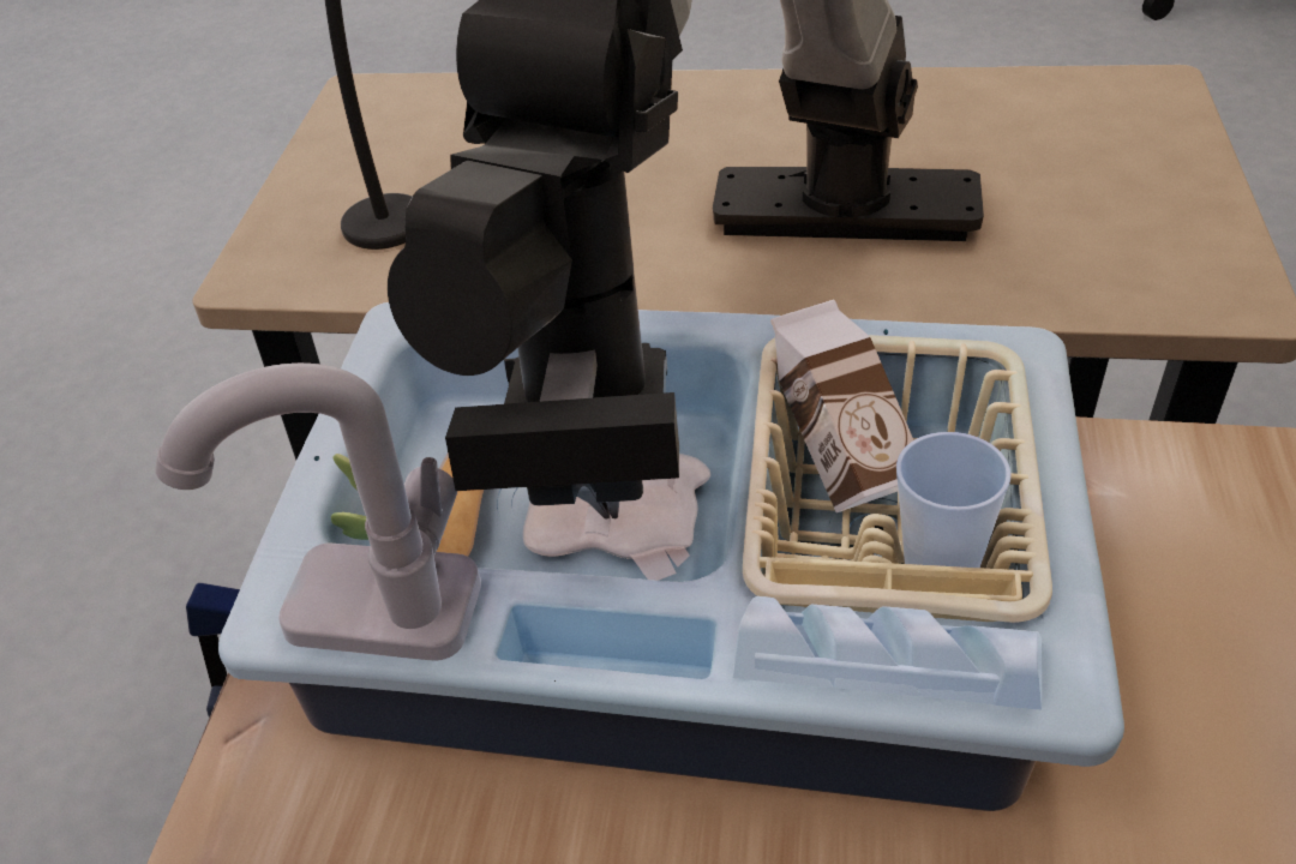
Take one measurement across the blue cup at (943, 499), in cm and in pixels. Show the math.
True span: about 4.4 cm
Opposite edges: (899, 499), (1002, 499)
Span in pixels = 1002 - 899 = 103 px
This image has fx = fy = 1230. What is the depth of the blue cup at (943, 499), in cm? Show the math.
Distance = focal length * true span / span in pixels = 1230 * 4.4 / 103 = 52.5 cm
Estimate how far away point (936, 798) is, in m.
0.551
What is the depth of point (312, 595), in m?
0.565
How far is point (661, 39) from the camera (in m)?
0.481
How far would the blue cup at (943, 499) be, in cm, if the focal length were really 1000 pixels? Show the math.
Distance = focal length * true span / span in pixels = 1000 * 4.4 / 103 = 42.7 cm
